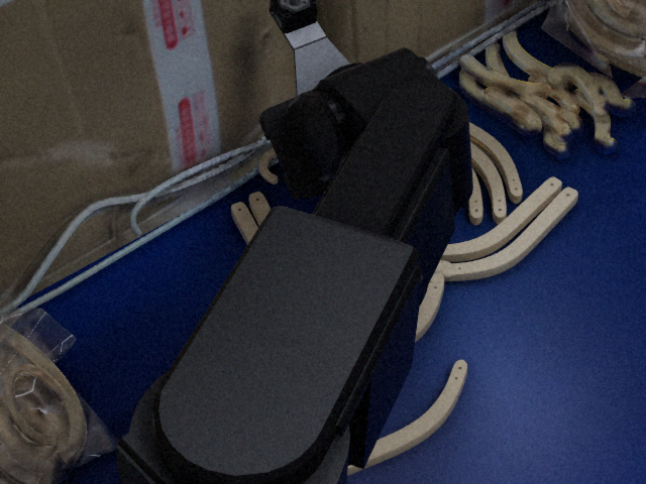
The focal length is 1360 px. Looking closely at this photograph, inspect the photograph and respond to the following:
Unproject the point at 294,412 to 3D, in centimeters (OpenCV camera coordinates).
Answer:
(-1.3, 7.6, 60.3)

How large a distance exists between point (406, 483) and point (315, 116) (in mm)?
240

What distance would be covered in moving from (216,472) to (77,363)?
381 mm

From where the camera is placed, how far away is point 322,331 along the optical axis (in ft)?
2.087

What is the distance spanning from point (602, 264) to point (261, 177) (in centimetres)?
26.4

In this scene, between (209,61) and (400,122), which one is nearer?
(400,122)

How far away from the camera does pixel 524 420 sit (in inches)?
35.28

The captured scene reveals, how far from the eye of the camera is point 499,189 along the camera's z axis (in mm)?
1015

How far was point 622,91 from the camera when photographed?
1092mm

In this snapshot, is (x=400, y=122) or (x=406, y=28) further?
(x=406, y=28)

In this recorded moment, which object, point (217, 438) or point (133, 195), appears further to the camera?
point (133, 195)

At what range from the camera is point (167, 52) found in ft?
3.135

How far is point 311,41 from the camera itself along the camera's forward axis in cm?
93.3

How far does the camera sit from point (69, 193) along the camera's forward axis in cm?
97.8

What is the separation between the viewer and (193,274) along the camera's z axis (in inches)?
38.83

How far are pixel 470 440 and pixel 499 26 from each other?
393 mm

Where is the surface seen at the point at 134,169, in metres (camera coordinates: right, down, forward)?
(-0.139, -0.053, 1.007)
